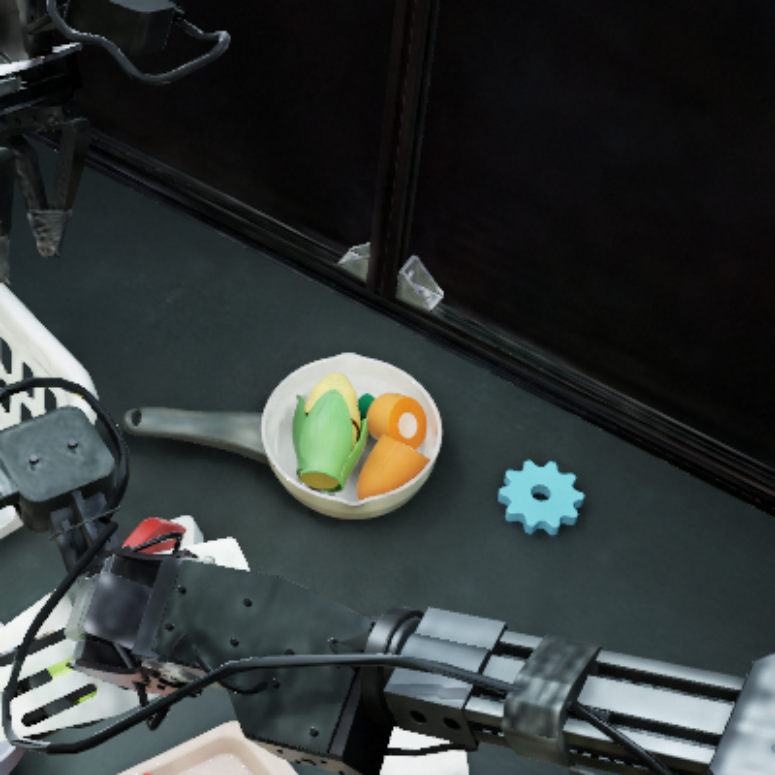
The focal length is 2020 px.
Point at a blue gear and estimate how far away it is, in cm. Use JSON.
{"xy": [522, 481], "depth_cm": 130.6}
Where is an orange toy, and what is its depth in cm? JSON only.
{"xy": [396, 469], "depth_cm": 127.9}
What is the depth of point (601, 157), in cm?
121.5
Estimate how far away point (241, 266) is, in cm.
143.8
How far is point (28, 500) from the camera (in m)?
0.922
